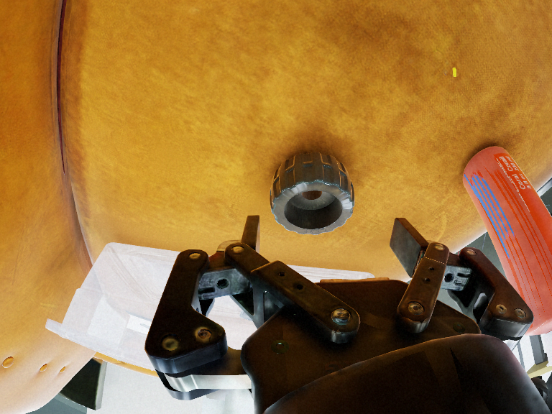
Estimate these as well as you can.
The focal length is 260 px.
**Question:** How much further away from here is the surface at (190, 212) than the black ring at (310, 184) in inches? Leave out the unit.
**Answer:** 2.9

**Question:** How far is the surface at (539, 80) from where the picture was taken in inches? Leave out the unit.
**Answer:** 4.2

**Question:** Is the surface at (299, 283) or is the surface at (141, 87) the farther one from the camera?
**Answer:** surface at (141, 87)

